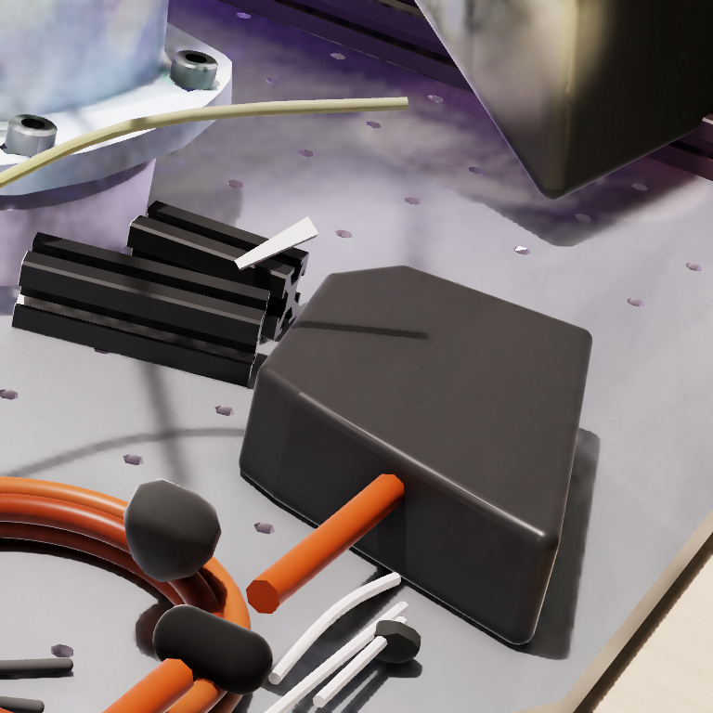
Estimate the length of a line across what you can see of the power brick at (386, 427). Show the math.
Real span ~ 8.2 cm
Edge pixels: (255, 381), (568, 492)
Span in pixels = sqrt((568 - 255)**2 + (492 - 381)**2) = 332 px
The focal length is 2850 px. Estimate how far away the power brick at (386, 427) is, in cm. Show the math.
Depth = focal length * real span / span in pixels = 2850 * 8.2 / 332 = 70.4 cm
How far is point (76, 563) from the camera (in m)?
0.66
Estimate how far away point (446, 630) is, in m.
0.66
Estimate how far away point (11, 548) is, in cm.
65.5
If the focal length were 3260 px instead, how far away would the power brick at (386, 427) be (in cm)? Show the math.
Depth = focal length * real span / span in pixels = 3260 * 8.2 / 332 = 80.5 cm
